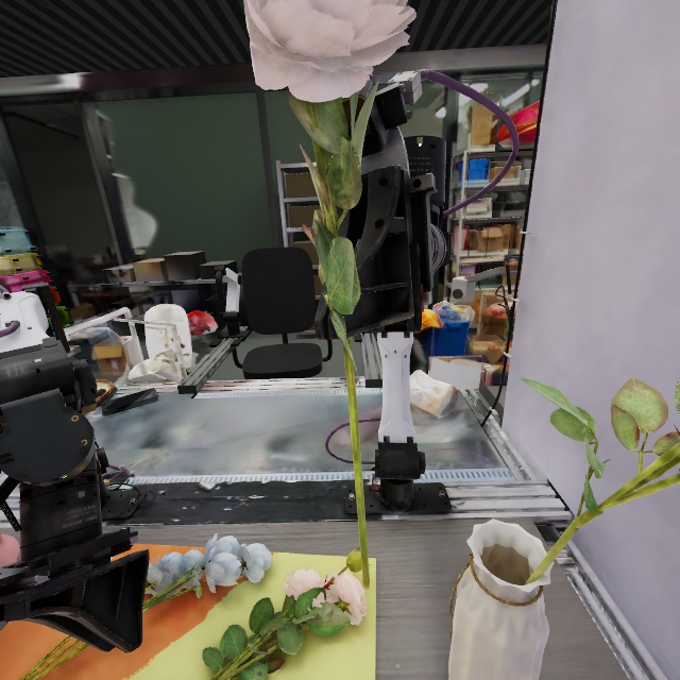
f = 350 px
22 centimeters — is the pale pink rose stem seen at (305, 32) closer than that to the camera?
yes
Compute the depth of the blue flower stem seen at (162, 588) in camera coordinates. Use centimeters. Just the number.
51.3
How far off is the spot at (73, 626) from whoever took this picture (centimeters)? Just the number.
30.8
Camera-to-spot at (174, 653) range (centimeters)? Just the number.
45.3
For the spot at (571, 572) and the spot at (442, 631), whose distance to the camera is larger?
spot at (571, 572)
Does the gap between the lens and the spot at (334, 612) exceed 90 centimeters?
no
